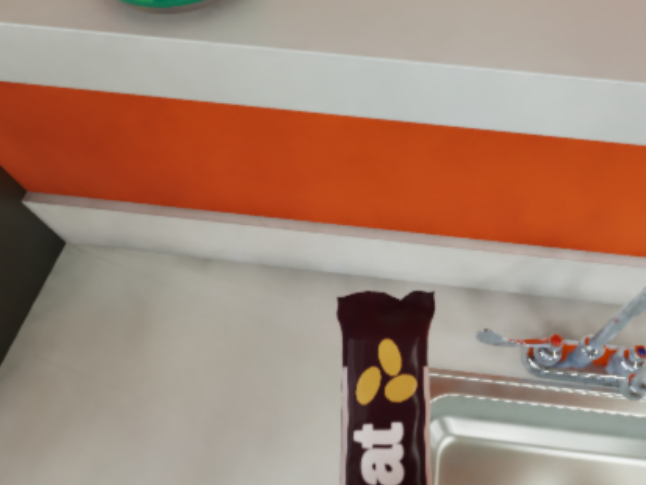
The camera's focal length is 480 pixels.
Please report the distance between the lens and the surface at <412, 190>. 54 cm.
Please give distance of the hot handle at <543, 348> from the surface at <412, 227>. 22 cm.
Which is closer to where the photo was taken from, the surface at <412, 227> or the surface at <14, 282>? The surface at <412, 227>.
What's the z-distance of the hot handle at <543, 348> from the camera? 56 cm.
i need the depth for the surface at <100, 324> 71 cm.
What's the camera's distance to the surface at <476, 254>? 59 cm.
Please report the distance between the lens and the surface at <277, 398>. 62 cm.
